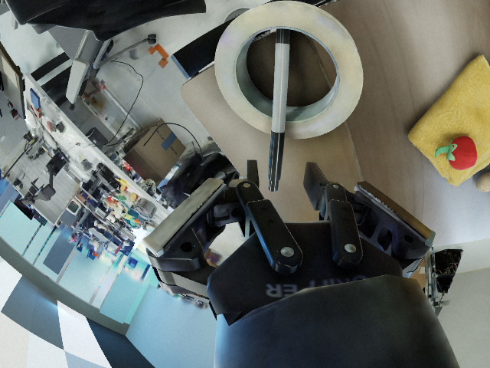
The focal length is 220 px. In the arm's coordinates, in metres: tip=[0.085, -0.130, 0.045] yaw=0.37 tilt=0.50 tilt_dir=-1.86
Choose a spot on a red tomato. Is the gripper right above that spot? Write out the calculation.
Red tomato: pixel (458, 148)
Where the gripper would land: (293, 128)
Error right in the picture ≈ 0.235 m
Error up in the picture ≈ 0.010 m (as if seen from straight overhead; perspective puts the point's pixel below the landing spot)
Picture right, in the arm's axes = (cos(yaw), sin(yaw)) = (cos(0.37), sin(0.37)) = (0.932, 0.362)
Picture up, in the arm's axes = (-sin(yaw), cos(yaw)) = (-0.362, 0.932)
Move = error right × picture right + error up × picture up = 0.235 × (0.932, 0.362) + 0.010 × (-0.362, 0.932) = (0.215, 0.094) m
Target = tip + move = (0.085, -0.130) + (0.215, 0.094) = (0.300, -0.036) m
Distance to move = √(0.215² + 0.094²) = 0.235 m
Lined up (within 0.02 m)? 0.235 ≥ 0.02, so no
